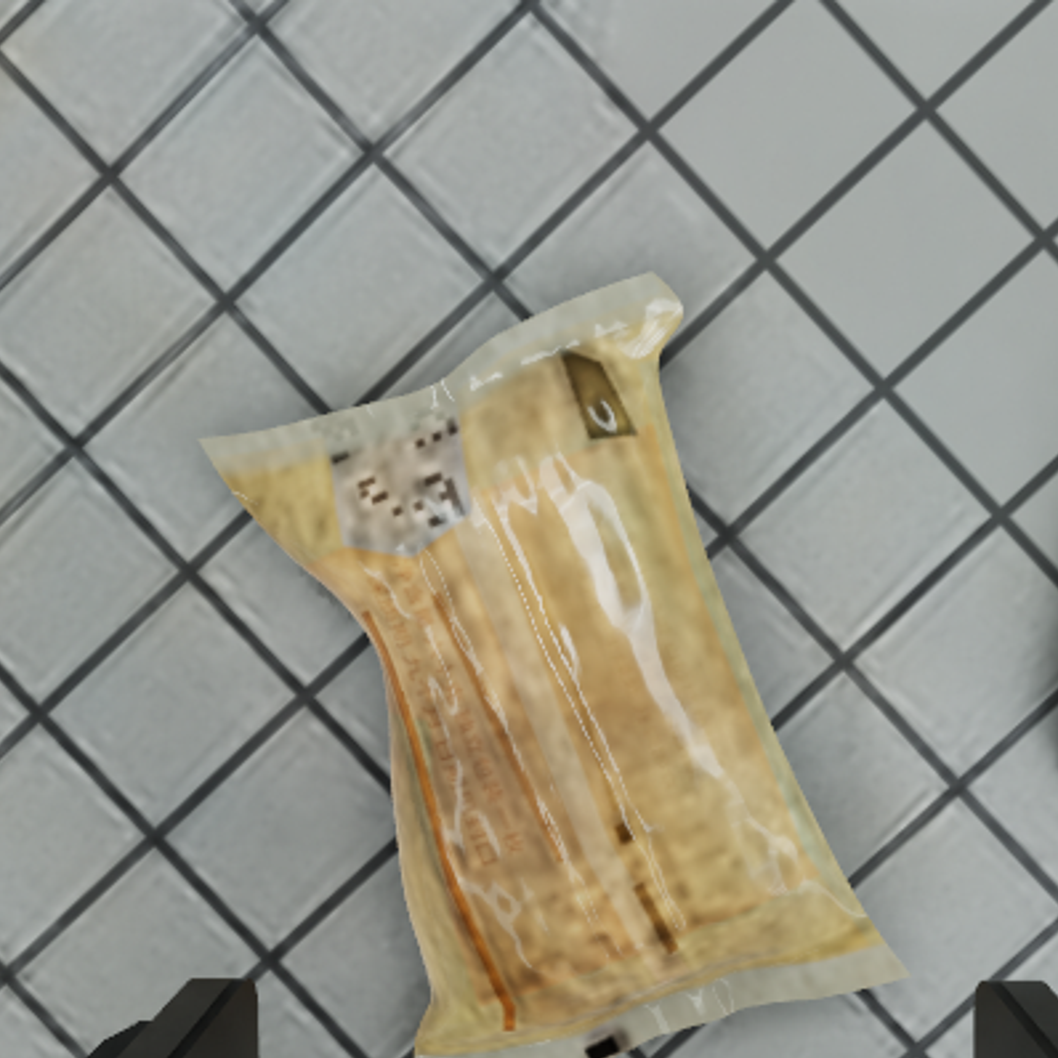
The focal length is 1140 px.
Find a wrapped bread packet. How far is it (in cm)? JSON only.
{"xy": [527, 519], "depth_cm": 22.3}
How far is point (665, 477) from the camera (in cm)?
22.9
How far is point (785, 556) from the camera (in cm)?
25.5
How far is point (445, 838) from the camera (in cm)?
22.8
